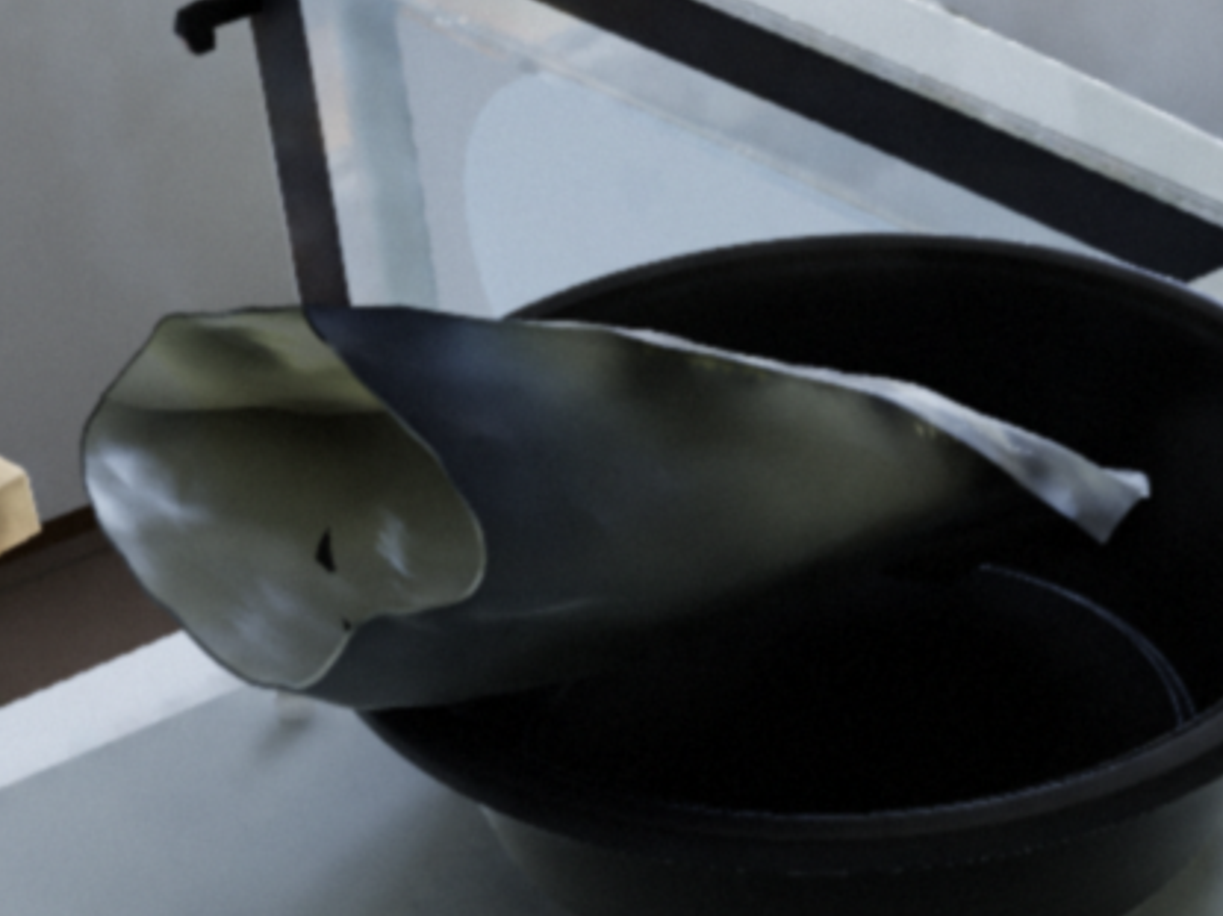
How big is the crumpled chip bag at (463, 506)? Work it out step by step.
Actual size ≈ 16.6 cm
Edges: (92, 506), (1130, 506)
Size in pixels = 1130 - 92 = 1038 px
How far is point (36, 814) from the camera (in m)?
0.537
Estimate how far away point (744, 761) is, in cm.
53.7
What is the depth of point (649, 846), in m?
0.443
